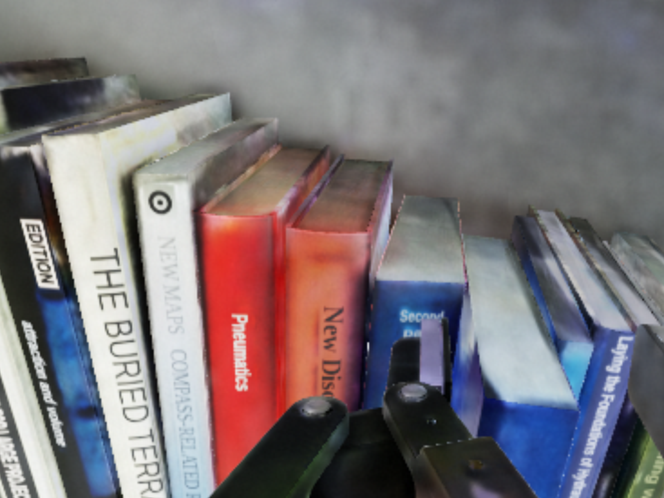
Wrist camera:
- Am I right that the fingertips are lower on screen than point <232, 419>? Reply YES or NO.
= NO.
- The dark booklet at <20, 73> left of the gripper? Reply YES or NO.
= YES.
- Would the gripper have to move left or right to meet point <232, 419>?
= left
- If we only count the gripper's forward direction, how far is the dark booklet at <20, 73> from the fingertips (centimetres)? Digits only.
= 15.2
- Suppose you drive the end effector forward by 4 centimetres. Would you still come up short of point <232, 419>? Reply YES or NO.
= YES.
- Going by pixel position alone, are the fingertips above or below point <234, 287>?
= Below.
